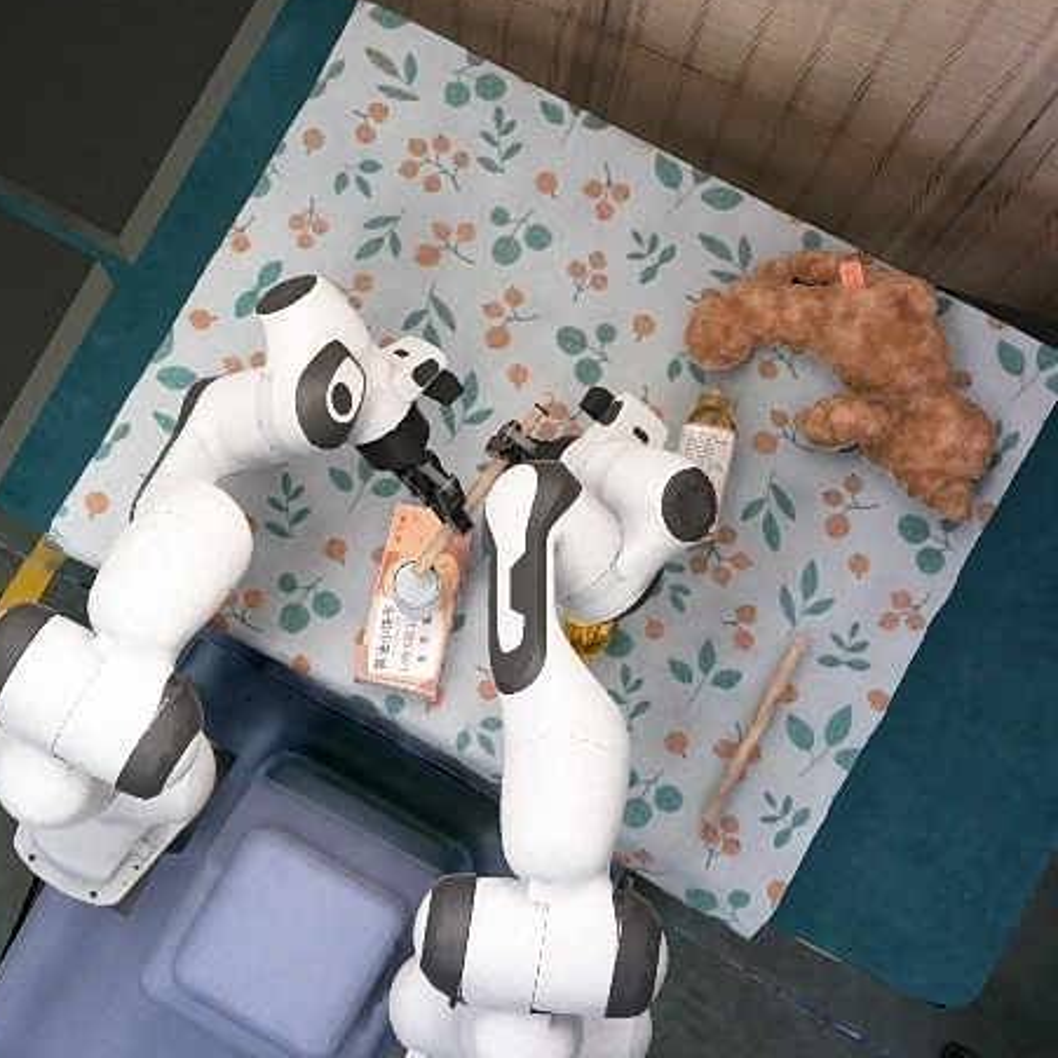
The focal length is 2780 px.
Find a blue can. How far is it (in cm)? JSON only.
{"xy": [416, 589], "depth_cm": 293.7}
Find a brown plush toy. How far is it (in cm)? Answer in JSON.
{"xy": [953, 437], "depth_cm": 301.8}
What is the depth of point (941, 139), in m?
3.241
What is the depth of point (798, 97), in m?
3.319
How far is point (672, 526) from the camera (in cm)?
258.0
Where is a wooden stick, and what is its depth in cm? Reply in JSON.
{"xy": [758, 721], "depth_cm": 307.6}
